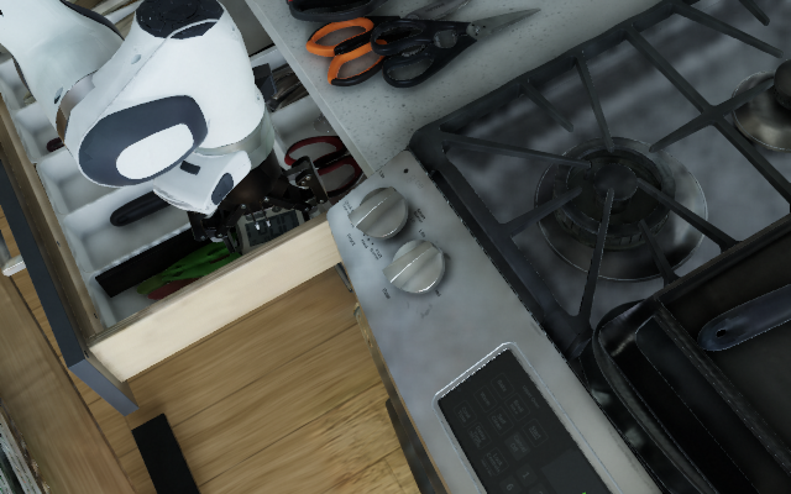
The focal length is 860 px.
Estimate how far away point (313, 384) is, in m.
1.74
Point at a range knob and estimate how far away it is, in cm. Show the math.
Pixel: (419, 263)
Edge pixels: (400, 288), (435, 245)
Size in pixels = √((435 − 400)² + (288 − 245)²) = 55 px
Physical size ≈ 5.4 cm
Distance = focal length × physical size / size in pixels = 860 × 5.4 / 55 = 84.4 cm
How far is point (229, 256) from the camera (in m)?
1.03
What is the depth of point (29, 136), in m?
1.12
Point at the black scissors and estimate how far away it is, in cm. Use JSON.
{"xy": [438, 51], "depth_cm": 94.4}
